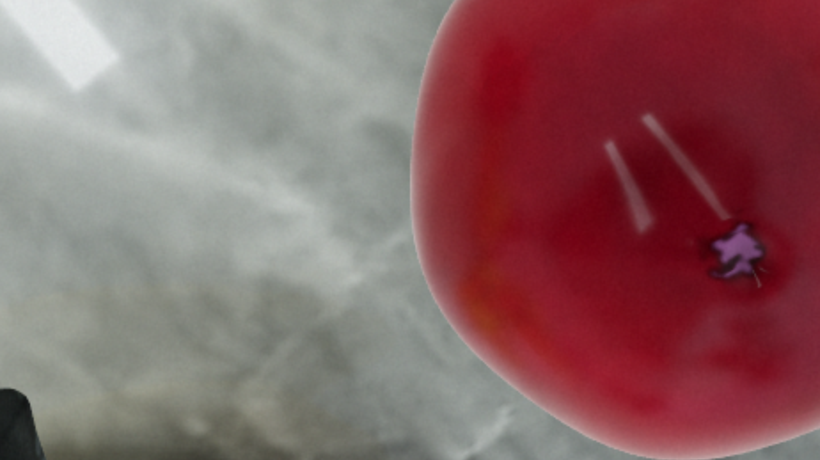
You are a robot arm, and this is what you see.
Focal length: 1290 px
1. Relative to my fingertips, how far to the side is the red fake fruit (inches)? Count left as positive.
-0.9
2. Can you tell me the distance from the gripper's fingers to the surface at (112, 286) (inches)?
4.8
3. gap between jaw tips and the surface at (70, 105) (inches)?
4.8
